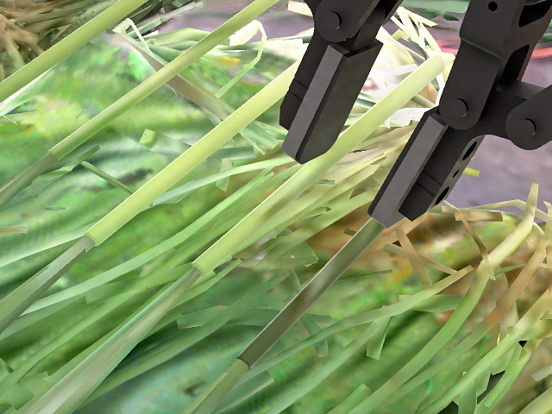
the spot at (301, 292) camera distance: 43.1 cm
estimated 3D distance, the spot at (193, 239) to the green onion stalk @ (37, 170): 5.4 cm
the spot at (166, 151) range from camera: 47.5 cm
the spot at (203, 146) z distance from camera: 45.8 cm
distance from the spot at (216, 243) to the spot at (166, 151): 5.2 cm
larger camera distance the green onion stalk @ (37, 170) or the spot at (493, 42): The green onion stalk @ (37, 170)
the spot at (236, 392) depth: 42.6 cm
